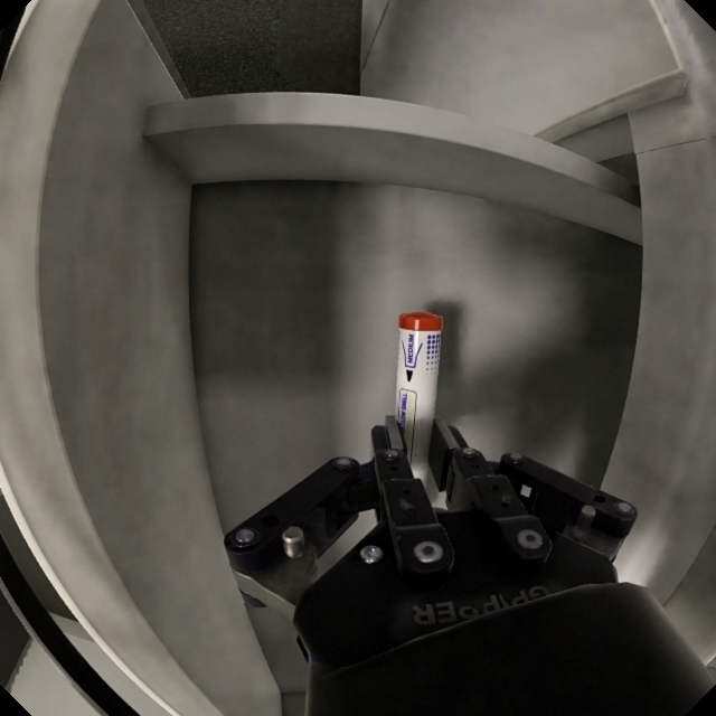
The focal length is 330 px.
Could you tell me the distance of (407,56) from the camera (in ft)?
1.050

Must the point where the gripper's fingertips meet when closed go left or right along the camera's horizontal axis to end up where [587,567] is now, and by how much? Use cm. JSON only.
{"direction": "right", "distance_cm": 3.2}

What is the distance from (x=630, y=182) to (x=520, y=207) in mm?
74

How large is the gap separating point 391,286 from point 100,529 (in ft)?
0.546

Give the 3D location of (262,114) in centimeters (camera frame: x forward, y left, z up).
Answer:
(8.8, 3.2, 8.2)

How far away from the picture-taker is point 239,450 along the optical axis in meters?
0.181

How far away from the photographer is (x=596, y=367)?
0.218 m

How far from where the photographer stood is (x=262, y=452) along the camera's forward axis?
18.4 cm

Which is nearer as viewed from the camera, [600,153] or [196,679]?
[196,679]

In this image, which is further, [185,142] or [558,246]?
[558,246]

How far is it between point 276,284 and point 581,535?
17.0 cm

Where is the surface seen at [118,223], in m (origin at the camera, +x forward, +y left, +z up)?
(0.079, 0.074, 0.042)

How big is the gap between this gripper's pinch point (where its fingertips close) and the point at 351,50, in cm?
110.5

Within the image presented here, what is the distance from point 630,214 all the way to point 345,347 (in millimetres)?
190

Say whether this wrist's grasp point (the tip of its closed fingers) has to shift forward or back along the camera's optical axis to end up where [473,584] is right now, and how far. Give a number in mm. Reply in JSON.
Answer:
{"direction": "back", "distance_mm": 105}

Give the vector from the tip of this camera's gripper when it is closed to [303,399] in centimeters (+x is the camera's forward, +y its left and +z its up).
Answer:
(1.4, 5.7, 1.5)

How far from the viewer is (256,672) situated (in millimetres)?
187

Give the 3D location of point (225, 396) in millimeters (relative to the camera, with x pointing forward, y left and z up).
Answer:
(173, 73, -21)

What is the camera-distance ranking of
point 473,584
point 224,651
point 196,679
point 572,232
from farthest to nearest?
point 572,232 → point 224,651 → point 196,679 → point 473,584

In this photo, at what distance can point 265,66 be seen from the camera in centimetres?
67.8

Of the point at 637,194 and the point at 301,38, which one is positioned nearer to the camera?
the point at 637,194

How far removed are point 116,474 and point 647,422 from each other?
208 millimetres

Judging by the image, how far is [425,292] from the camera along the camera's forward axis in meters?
0.180

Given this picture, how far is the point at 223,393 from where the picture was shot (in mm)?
173

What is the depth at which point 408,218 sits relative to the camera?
0.169 metres

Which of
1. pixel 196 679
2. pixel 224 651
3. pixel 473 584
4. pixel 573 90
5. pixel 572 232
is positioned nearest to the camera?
pixel 473 584

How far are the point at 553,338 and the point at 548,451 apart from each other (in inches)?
3.58
